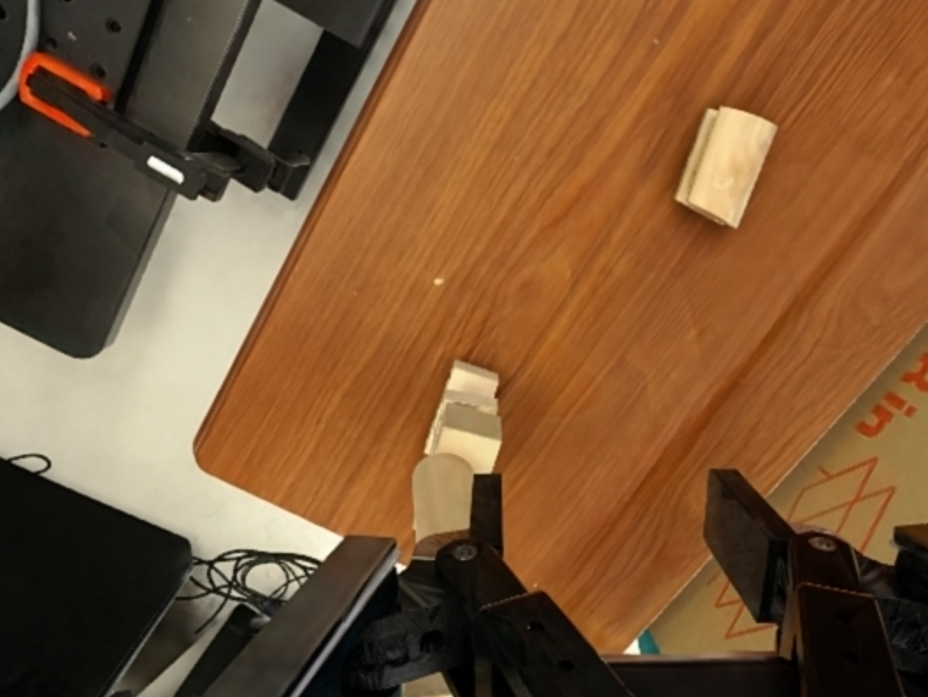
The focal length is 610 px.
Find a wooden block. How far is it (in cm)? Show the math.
Pixel: (721, 160)
Edge pixels: (691, 151), (757, 177)
Size in pixels = sqrt((757 - 691)^2 + (177 - 151)^2) = 71 px
Physical size: about 3.8 cm
Distance = focal length * physical size / size in pixels = 610 * 3.8 / 71 = 32.6 cm
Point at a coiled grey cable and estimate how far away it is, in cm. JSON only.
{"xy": [32, 16], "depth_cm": 31.4}
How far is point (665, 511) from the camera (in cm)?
42.2
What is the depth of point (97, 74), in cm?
33.2
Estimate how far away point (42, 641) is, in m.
0.96
